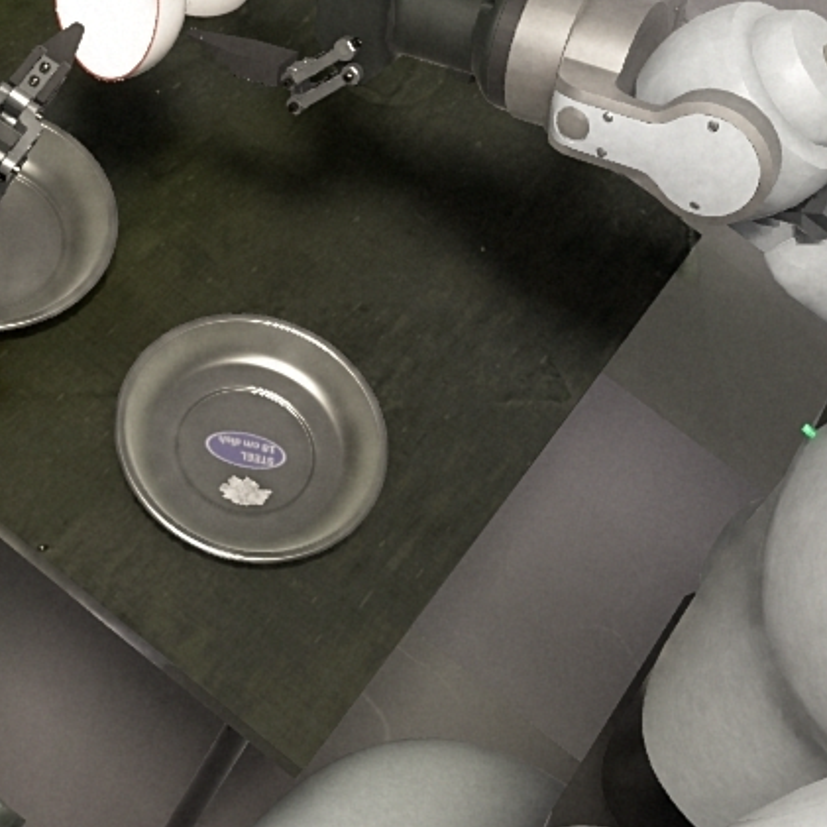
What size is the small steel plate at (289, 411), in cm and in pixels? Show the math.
Physical size ≈ 16.2 cm
Opposite edges: (126, 375), (376, 500)
Size in the image = √((376 - 126)² + (500 - 375)²) = 280 px
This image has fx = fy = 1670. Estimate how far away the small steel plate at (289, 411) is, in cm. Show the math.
Distance = focal length × physical size / size in the image = 1670 × 16.2 / 280 = 96.6 cm
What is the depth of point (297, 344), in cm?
101.5
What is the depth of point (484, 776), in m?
1.427
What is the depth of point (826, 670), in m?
0.527
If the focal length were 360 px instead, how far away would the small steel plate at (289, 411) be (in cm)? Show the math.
Distance = focal length × physical size / size in the image = 360 × 16.2 / 280 = 20.8 cm
